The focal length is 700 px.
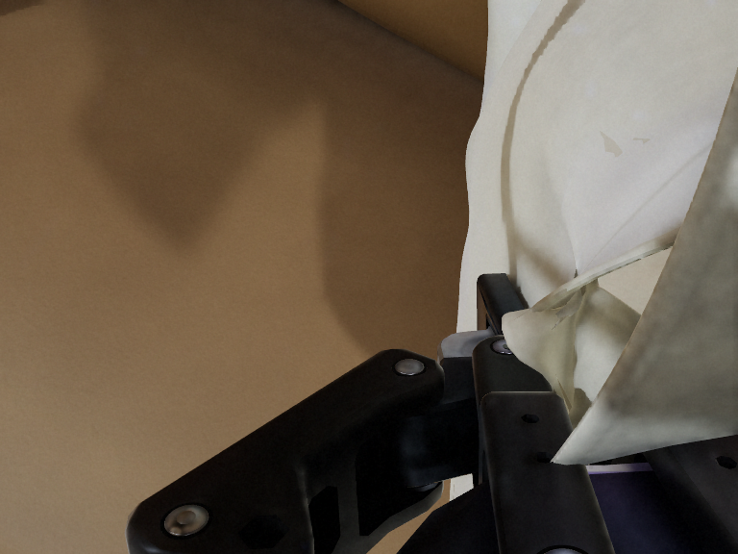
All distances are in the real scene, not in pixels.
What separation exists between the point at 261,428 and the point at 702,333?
0.06 meters

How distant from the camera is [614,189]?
0.10m

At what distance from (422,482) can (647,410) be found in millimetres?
57

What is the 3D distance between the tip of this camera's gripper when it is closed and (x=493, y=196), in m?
0.03

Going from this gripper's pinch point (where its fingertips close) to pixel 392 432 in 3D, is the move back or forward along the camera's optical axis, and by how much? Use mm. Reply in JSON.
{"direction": "back", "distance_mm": 52}

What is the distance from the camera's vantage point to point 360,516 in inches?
4.67

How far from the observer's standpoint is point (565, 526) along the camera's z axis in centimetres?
7.7

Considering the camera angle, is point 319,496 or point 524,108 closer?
point 319,496

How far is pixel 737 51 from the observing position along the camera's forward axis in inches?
3.75

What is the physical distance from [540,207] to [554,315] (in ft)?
0.12

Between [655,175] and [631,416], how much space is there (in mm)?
32

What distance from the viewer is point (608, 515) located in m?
0.09

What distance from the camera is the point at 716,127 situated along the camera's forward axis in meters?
0.08

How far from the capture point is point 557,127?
117mm

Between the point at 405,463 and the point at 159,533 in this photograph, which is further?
the point at 405,463

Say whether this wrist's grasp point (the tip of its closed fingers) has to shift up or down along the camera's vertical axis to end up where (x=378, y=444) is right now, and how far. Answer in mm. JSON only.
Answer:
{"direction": "down", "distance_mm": 22}

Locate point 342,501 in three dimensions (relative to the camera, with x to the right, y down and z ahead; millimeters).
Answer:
(-4, 34, 106)

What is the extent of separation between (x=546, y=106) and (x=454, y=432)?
0.06 meters

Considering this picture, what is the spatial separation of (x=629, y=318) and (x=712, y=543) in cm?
3.0

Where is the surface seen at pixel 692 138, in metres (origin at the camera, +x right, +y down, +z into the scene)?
(0.039, -0.017, 0.084)

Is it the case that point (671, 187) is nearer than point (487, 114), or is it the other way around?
point (671, 187)

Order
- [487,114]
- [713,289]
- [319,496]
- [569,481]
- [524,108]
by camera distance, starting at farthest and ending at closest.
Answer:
[487,114]
[524,108]
[319,496]
[569,481]
[713,289]

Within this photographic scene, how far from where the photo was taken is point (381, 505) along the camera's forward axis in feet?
0.40

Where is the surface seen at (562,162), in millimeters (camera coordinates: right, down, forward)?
(31, -18, 112)

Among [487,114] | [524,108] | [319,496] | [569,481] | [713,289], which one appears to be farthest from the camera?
[487,114]

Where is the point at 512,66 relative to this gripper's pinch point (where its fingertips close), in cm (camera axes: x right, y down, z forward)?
(0.5, -6.7, 2.5)

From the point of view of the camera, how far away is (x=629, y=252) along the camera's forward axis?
86mm
